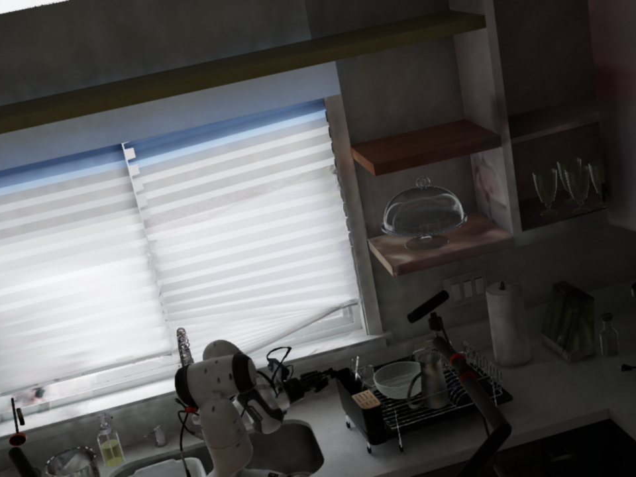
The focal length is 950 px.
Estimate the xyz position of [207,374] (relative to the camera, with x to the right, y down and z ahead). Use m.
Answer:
(-0.286, 0.353, 2.467)

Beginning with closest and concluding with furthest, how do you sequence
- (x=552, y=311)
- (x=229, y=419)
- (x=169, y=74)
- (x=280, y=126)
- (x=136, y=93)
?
(x=229, y=419) → (x=136, y=93) → (x=169, y=74) → (x=280, y=126) → (x=552, y=311)

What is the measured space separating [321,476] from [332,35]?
56.28 inches

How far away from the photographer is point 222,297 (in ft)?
10.971

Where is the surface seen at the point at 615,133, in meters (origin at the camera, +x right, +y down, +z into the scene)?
(0.960, -0.339, 3.049)

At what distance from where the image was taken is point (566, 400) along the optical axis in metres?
3.118

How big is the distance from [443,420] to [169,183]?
1.197 meters

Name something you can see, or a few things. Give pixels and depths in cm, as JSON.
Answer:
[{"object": "cake stand", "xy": [429, 239], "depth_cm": 321.5}, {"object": "cake dome", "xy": [409, 218], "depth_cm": 308.5}, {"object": "utensil holder", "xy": [372, 422], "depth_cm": 295.0}, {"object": "paper towel roll", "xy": [511, 307], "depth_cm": 332.4}, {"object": "dark green container", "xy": [557, 332], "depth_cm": 341.3}, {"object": "metal drinkware container", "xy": [428, 371], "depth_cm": 300.7}]

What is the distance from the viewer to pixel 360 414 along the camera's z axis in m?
2.991

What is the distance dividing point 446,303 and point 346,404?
62.7 centimetres

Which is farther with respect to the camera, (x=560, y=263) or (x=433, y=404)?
(x=560, y=263)

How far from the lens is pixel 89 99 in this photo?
2.763 m

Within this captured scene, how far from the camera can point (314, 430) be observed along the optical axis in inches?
127.67

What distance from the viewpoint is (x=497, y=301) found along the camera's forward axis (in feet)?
10.915

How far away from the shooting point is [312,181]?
10.777 ft

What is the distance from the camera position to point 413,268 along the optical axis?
3.106 metres

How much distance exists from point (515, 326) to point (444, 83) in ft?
2.915
